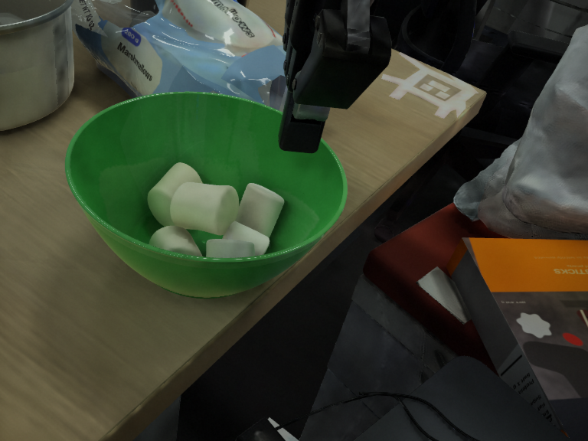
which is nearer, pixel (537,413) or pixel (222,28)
pixel (537,413)
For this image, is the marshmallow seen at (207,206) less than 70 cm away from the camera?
Yes
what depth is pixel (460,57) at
Estimated at 129.5 cm.
